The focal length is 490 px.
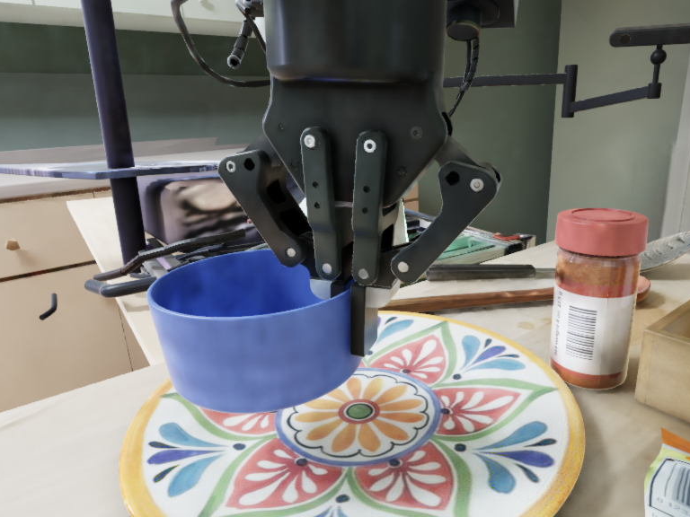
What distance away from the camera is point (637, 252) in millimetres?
288

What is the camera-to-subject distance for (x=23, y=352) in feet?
4.919

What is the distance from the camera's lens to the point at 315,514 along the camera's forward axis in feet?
0.747

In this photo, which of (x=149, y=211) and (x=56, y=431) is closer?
(x=56, y=431)

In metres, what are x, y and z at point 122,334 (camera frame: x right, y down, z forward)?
(-0.711, 0.245, 1.641)

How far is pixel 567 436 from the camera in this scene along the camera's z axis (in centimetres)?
25.3

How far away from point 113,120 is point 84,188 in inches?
34.96

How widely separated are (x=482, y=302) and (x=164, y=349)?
0.313 metres

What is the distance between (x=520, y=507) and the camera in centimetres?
21.1

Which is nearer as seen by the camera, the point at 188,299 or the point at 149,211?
the point at 188,299

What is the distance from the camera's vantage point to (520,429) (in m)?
0.268

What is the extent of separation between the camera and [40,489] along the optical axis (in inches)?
10.83

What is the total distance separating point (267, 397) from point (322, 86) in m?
0.135

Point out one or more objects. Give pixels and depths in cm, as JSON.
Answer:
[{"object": "wooden spoon", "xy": [404, 305], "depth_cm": 45.6}, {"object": "metal spoon", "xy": [463, 269], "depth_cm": 53.8}, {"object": "flat grey slab", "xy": [187, 166], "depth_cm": 75.4}, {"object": "blue container", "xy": [286, 349], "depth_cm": 21.2}, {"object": "red lidded jar", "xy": [603, 322], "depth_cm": 30.3}]

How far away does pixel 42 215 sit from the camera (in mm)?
1453

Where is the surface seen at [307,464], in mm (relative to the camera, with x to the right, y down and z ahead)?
(-20, 111, 267)

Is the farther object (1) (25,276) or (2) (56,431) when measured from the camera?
(1) (25,276)

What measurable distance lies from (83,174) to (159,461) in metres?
0.559
